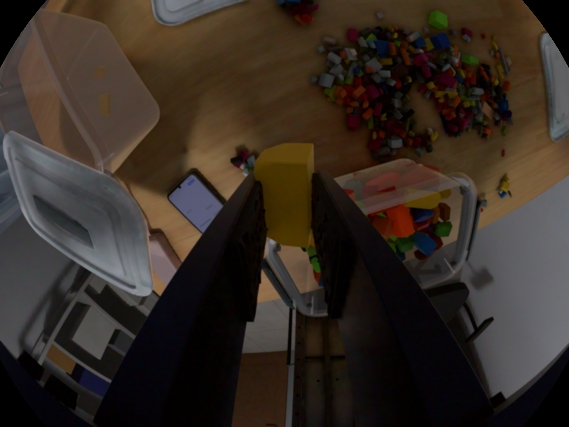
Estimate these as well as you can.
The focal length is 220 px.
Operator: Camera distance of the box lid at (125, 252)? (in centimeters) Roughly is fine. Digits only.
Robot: 20
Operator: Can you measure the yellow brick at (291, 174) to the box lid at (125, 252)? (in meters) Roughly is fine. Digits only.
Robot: 0.23
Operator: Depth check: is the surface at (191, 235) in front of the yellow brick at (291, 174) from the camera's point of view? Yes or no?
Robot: No
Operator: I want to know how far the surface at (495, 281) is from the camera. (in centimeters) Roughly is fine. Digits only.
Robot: 92
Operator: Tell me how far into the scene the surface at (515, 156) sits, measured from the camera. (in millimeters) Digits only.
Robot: 251
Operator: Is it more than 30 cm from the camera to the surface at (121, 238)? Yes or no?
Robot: No
